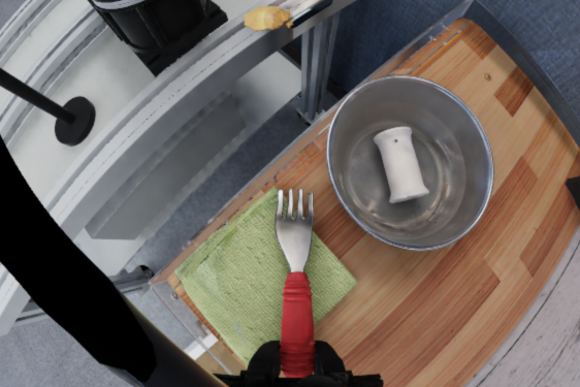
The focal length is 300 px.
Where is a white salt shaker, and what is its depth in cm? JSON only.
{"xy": [397, 170], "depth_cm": 20.2}
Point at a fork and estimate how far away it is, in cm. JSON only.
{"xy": [296, 282], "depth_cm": 19.2}
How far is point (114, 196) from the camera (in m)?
0.443
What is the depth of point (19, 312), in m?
0.250
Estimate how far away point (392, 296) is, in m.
0.219
